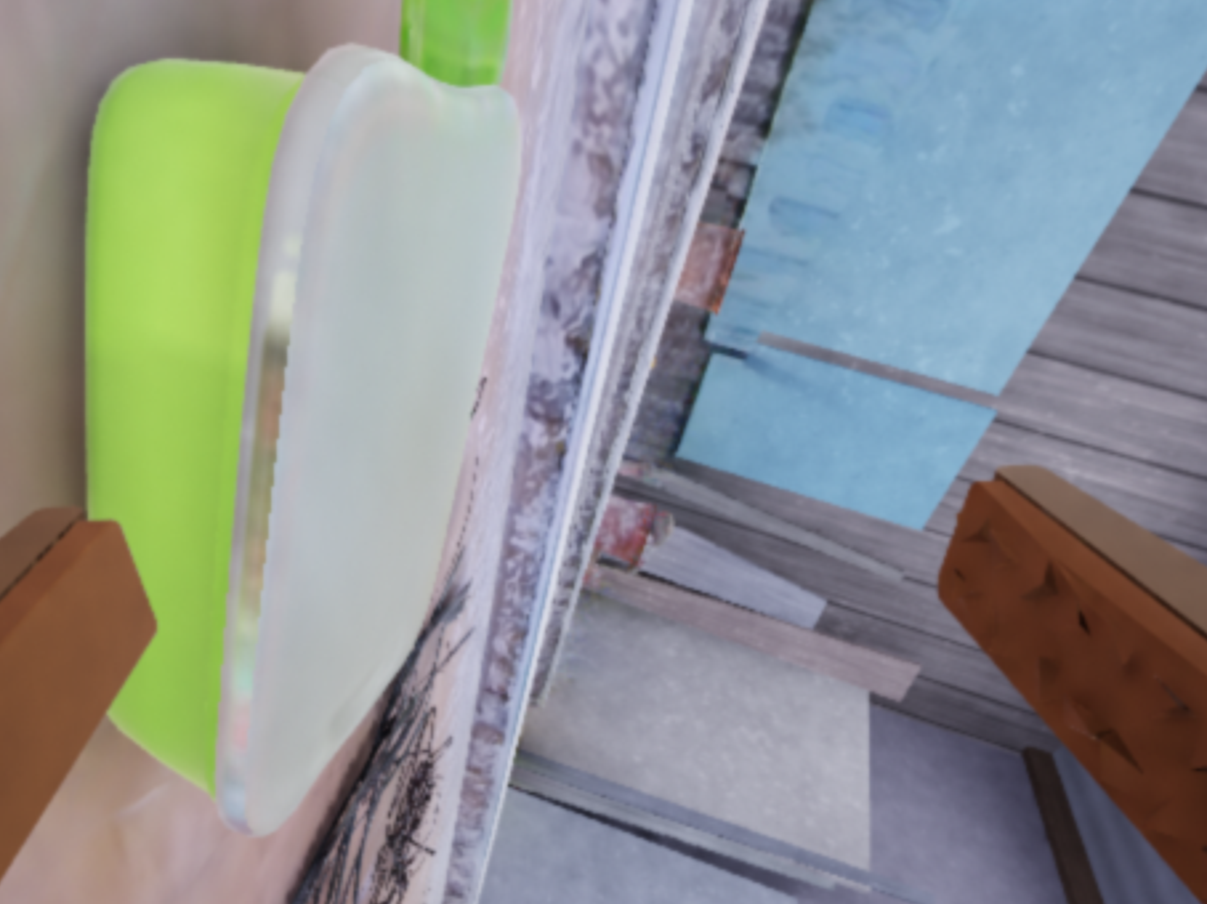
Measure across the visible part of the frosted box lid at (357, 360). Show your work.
Physical span ≈ 15.8 cm
Edge pixels: (263, 834), (416, 69)
Apparent span = √((416 − 263)² + (834 − 69)²) = 780 px
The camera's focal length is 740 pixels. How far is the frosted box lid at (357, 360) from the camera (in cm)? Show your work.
Depth = focal length × physical span / apparent span = 740 × 15.8 / 780 = 15.0 cm
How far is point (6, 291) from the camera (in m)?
0.12
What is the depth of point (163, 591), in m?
0.15
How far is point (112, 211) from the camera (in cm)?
12.9
